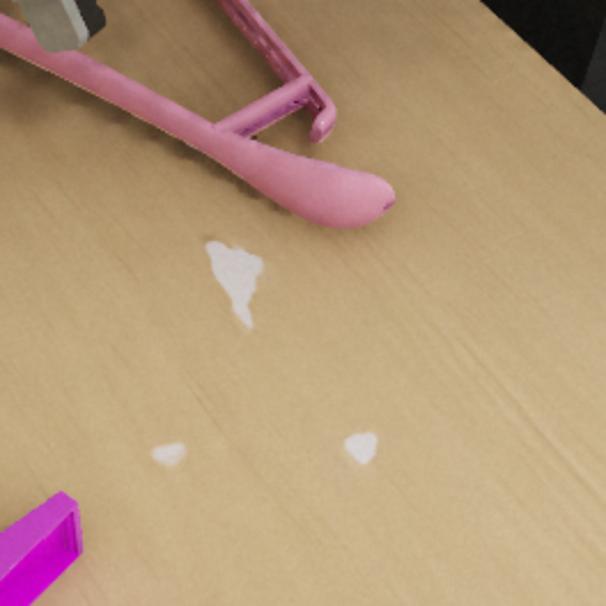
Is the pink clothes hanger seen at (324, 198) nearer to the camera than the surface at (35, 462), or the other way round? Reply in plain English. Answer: The surface at (35, 462) is in front.
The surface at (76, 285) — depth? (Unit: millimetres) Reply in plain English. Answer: 420 mm from the camera.
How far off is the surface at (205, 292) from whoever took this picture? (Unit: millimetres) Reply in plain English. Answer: I'd say 423 mm.
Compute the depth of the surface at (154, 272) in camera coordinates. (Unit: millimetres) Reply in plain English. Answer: Close to 426 mm.
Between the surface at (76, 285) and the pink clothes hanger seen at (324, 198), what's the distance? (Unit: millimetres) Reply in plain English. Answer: Estimated: 88 mm.
